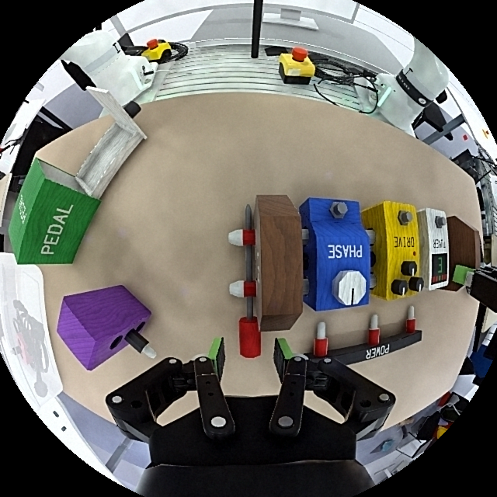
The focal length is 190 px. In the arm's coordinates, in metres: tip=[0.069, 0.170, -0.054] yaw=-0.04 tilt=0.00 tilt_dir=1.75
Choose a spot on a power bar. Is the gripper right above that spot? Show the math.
Power bar: at (407, 336)
Spot straight below the gripper: (249, 344)
Gap right in the picture ≈ 0.211 m
Gap up in the picture ≈ -0.031 m, ignoring height (the point only appears above the landing spot because of the viewpoint)
Picture right, in the arm's axes = (cos(yaw), sin(yaw)) = (cos(-0.04), sin(-0.04)) = (0.999, -0.040)
Picture up, in the arm's axes = (-sin(yaw), cos(yaw)) = (0.040, 0.999)
Move = gap right * picture right + gap up * picture up = 0.211 * (0.999, -0.040) + (-0.031) * (0.040, 0.999) = (0.210, -0.039) m
New position = tip + move = (0.069, 0.170) + (0.210, -0.039) = (0.279, 0.131) m
Length of the move = sqrt(0.210^2 + (-0.039)^2) = 0.214 m
Lined up (within 0.02 m)? 0.214 >= 0.02, so no
